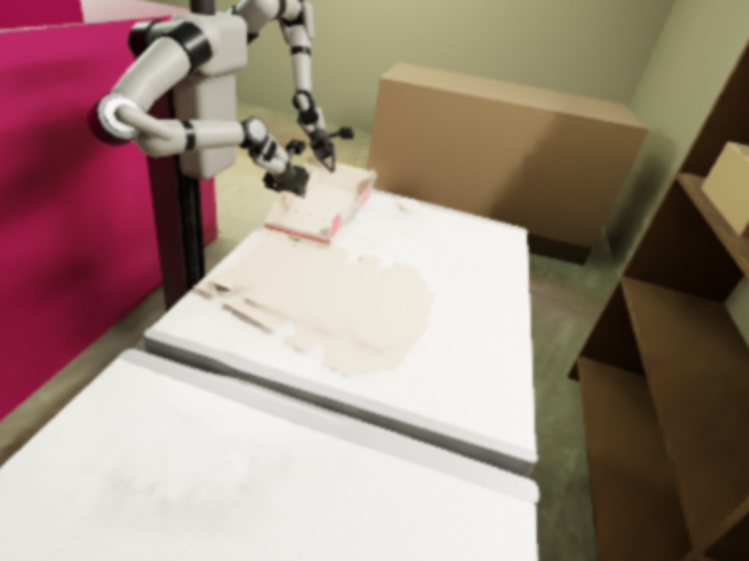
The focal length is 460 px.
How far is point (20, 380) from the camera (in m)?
1.590
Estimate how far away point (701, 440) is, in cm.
113.8
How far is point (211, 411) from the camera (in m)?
0.711
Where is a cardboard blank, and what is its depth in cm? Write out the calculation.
Position in the image: (371, 301)
Edges: (243, 256), (426, 317)
Span in pixels = √((426 − 243)² + (317 − 256)²) = 193 px
Real span ≈ 43.7 cm
Distance = focal length × real span ÷ span in pixels = 460 × 43.7 ÷ 193 = 104.2 cm
